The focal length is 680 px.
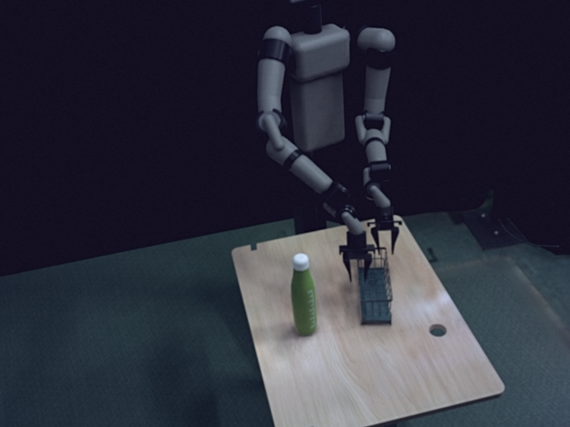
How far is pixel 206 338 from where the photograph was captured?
2909mm

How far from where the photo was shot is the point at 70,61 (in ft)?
9.371

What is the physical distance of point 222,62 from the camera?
297.0 centimetres

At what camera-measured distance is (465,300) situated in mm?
2959

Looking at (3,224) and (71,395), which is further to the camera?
(3,224)

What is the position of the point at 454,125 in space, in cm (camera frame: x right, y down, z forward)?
(79.5, -41.3, 318.0)

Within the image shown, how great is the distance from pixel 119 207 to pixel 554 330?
203.6 cm

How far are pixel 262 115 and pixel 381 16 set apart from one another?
1.188 meters

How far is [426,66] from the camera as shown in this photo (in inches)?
119.78

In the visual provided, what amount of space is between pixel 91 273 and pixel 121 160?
0.591 metres

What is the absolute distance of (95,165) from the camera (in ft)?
10.280

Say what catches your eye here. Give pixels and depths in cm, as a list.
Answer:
- dark gray wire basket (379, 309): 196.6 cm
- green bottle (308, 309): 188.3 cm

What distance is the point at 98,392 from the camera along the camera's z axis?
2724 millimetres

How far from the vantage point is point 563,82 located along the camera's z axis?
8.893 ft

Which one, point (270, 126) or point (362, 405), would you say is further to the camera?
point (270, 126)

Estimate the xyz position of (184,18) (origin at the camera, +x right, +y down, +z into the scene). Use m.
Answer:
(-0.421, -0.823, 2.855)

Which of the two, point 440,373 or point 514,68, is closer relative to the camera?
point 440,373

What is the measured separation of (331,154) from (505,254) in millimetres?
943
